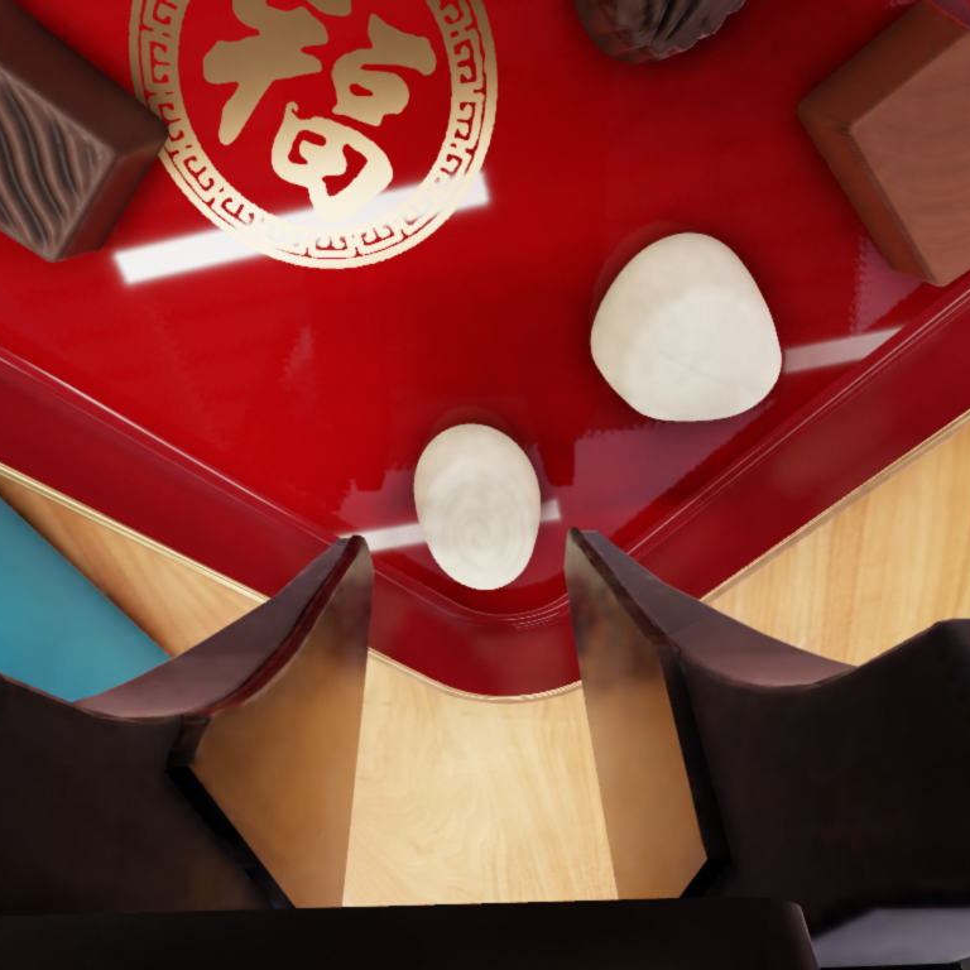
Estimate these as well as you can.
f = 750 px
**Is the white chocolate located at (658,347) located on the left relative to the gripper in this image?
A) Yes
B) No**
B

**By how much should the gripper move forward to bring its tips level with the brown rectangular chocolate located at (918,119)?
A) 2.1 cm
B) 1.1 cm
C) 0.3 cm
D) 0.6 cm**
A

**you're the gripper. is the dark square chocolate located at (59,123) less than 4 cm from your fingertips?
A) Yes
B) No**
B

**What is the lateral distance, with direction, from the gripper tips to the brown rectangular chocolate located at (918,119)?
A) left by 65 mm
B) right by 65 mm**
B

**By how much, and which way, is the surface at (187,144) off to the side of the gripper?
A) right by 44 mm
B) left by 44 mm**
B

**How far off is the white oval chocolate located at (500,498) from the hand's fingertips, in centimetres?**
1.0 cm.

